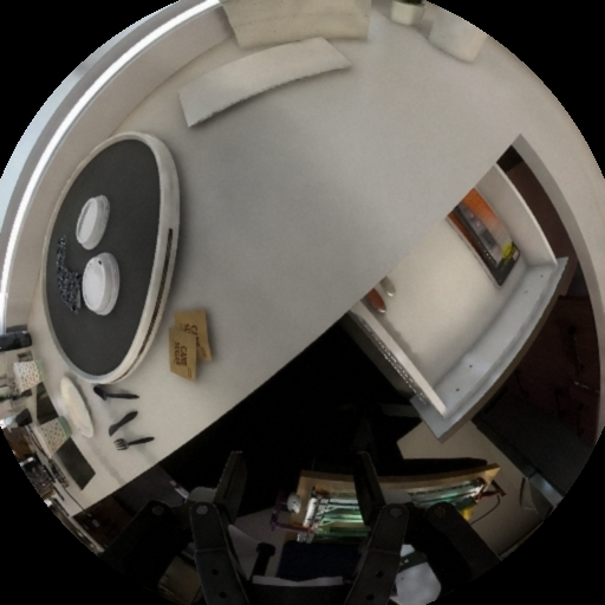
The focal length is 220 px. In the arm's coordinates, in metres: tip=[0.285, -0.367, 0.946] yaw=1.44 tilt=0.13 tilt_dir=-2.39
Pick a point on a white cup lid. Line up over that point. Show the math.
White cup lid: at (106, 287)
Going straight down, the gripper lands at: (323, 313)
Error right in the image ≈ -0.269 m
Error up in the image ≈ 0.106 m
Image right, in the arm's axes = (cos(yaw), sin(yaw)) = (cos(1.44), sin(1.44)) = (0.130, 0.991)
Image up, in the arm's axes = (-sin(yaw), cos(yaw)) = (-0.991, 0.130)
Move = error right · image right + error up · image up = -0.269 · (0.130, 0.991) + 0.106 · (-0.991, 0.130) = (-0.140, -0.253) m
Target = tip + move = (0.285, -0.367) + (-0.140, -0.253) = (0.145, -0.620) m
Length of the move = √((-0.140)² + (-0.253)²) = 0.289 m
Lined up before the move (within 0.02 m)? 0.289 ≥ 0.02, so no
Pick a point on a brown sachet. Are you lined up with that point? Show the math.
Brown sachet: at (192, 319)
Going straight down, the gripper lands at: (323, 313)
Error right in the image ≈ -0.142 m
Error up in the image ≈ 0.064 m, after correcting for the viewing angle (in raw pixels, the point is below the landing spot)
Image right, in the arm's axes = (cos(yaw), sin(yaw)) = (cos(1.44), sin(1.44)) = (0.130, 0.991)
Image up, in the arm's axes = (-sin(yaw), cos(yaw)) = (-0.991, 0.130)
Move = error right · image right + error up · image up = -0.142 · (0.130, 0.991) + 0.064 · (-0.991, 0.130) = (-0.082, -0.132) m
Target = tip + move = (0.285, -0.367) + (-0.082, -0.132) = (0.203, -0.499) m
Length of the move = √((-0.082)² + (-0.132)²) = 0.155 m
Lined up (within 0.02 m)? 0.155 ≥ 0.02, so no
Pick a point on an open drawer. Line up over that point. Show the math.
Open drawer: at (467, 337)
Going straight down, the gripper lands at: (323, 313)
Error right in the image ≈ 0.296 m
Error up in the image ≈ 0.011 m, after correcting for the viewing angle (in raw pixels, the point is below the landing spot)
Image right, in the arm's axes = (cos(yaw), sin(yaw)) = (cos(1.44), sin(1.44)) = (0.130, 0.991)
Image up, in the arm's axes = (-sin(yaw), cos(yaw)) = (-0.991, 0.130)
Move = error right · image right + error up · image up = 0.296 · (0.130, 0.991) + 0.011 · (-0.991, 0.130) = (0.028, 0.295) m
Target = tip + move = (0.285, -0.367) + (0.028, 0.295) = (0.313, -0.072) m
Length of the move = √(0.028² + 0.295²) = 0.296 m
Lined up before the move (within 0.02 m)? 0.296 ≥ 0.02, so no
